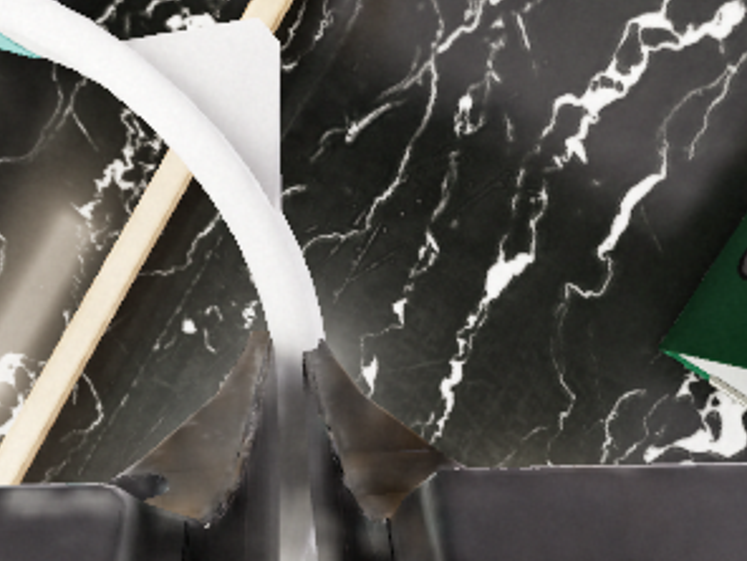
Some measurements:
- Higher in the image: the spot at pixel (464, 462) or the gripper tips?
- In the image, the gripper tips appear higher than the spot at pixel (464, 462).
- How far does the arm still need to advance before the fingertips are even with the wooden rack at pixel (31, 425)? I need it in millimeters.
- 64 mm in the pointing direction.
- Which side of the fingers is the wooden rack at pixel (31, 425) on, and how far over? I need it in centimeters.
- For the wooden rack at pixel (31, 425): 10.7 cm left.
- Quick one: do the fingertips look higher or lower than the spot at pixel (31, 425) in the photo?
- In the photo, the fingertips appear higher than the spot at pixel (31, 425).
